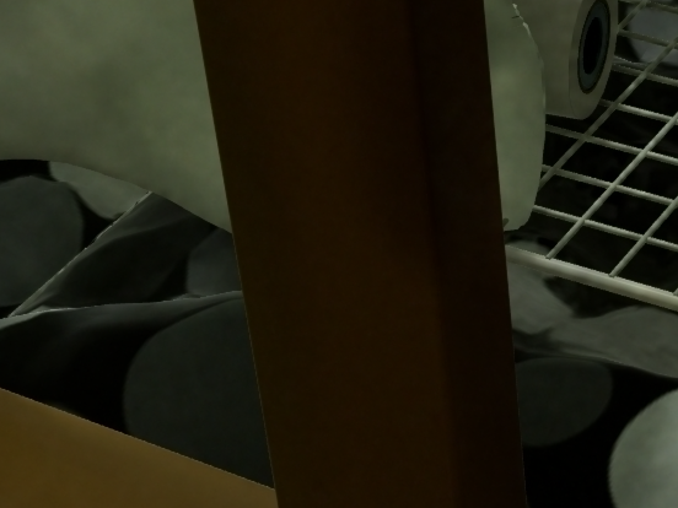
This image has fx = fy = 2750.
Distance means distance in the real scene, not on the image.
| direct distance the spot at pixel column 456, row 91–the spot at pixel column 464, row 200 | 40 mm. |
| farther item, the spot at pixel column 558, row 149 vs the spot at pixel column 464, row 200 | The spot at pixel column 558, row 149. |
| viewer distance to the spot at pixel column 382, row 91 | 771 mm. |
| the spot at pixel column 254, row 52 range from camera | 790 mm. |
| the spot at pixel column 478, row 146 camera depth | 808 mm. |
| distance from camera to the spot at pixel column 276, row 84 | 794 mm. |
